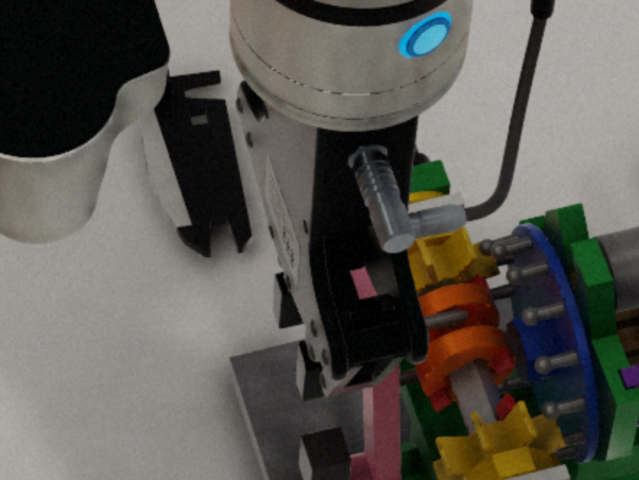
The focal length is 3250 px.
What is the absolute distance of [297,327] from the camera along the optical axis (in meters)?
1.050

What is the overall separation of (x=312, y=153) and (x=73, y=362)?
0.280 m

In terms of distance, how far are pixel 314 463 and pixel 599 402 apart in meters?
0.089

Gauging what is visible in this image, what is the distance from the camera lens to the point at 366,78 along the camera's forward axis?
74.0cm

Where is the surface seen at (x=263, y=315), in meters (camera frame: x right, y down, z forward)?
(-0.018, 0.025, 1.052)

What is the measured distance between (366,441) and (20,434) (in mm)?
126

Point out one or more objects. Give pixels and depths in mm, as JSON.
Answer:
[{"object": "blue pegged disc", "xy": [550, 359], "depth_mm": 900}, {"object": "pinion", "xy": [529, 451], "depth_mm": 901}]

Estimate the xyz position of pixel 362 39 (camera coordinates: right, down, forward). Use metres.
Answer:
(0.010, -0.045, 0.727)

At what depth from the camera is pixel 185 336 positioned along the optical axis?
1047 mm

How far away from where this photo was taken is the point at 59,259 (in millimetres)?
1061

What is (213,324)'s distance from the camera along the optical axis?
3.443ft

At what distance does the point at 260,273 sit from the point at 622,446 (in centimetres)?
18.8

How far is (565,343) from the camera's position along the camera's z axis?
910 millimetres

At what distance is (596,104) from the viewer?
3.605 feet

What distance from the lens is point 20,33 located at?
688mm
